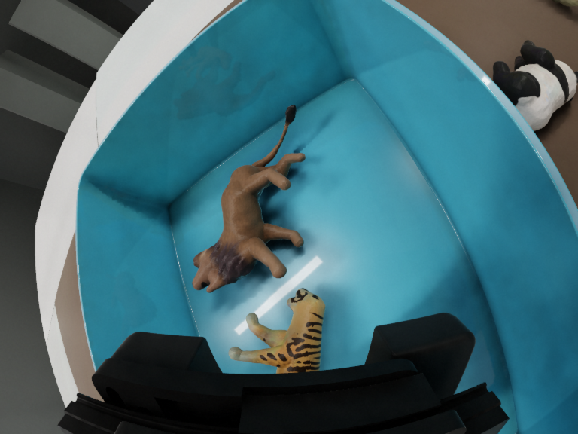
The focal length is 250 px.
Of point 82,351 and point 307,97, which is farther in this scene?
point 82,351

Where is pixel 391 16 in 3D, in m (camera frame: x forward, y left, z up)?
(0.070, -0.039, 0.076)

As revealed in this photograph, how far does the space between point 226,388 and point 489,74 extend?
23.5cm

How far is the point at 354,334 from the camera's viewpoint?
146mm

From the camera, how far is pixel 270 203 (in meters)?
0.190

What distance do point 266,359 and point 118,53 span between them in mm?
863

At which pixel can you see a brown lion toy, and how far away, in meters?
(226, 267), 0.157 meters

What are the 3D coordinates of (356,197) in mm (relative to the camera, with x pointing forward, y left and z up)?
(162, -44, 13)

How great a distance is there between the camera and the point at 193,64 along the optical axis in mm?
131

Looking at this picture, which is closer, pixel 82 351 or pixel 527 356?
pixel 527 356

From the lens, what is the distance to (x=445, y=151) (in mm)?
98

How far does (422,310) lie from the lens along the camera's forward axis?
130 mm

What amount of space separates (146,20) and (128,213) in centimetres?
69.4

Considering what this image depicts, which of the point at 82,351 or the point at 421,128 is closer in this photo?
the point at 421,128

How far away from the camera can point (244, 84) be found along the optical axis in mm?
158

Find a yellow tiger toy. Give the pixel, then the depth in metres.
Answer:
(307,343), 0.125 metres

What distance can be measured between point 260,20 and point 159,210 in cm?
19.7

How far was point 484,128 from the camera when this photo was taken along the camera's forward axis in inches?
2.36

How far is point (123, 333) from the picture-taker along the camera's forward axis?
145 mm
